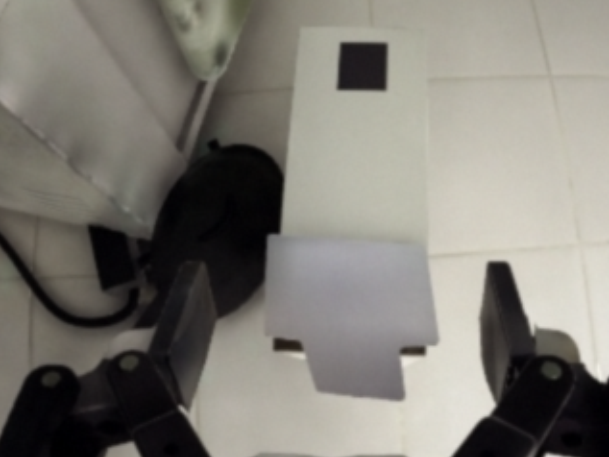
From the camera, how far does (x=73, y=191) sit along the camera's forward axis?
9.71 inches

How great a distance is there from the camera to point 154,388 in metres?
0.117

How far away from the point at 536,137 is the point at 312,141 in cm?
21.7

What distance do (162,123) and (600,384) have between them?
245mm

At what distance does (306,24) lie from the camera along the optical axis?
35.7 cm

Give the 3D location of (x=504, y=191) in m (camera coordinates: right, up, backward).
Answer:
(0.114, 0.021, -0.311)

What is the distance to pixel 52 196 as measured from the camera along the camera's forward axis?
0.264 metres

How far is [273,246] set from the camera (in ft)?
0.471

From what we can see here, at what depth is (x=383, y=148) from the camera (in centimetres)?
14.9

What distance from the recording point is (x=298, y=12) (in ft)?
1.182

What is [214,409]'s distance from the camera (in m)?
0.300

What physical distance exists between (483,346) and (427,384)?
15.2cm

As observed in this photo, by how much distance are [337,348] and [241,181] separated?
196 millimetres

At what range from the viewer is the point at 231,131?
0.342m

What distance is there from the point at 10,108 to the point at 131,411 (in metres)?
0.114

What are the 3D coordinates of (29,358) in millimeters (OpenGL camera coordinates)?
(-173, -80, -321)

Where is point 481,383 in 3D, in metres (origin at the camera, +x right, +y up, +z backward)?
(0.093, -0.083, -0.285)
